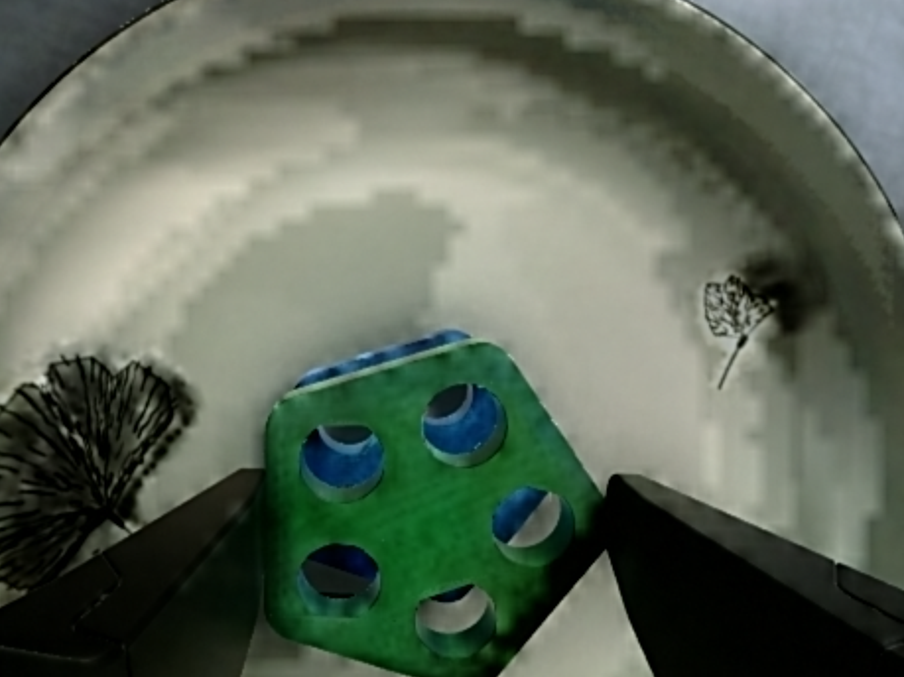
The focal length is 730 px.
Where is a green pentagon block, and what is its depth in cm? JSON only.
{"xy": [424, 489], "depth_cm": 10.5}
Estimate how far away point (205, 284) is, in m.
0.139
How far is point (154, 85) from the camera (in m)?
0.119
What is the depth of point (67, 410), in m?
0.137
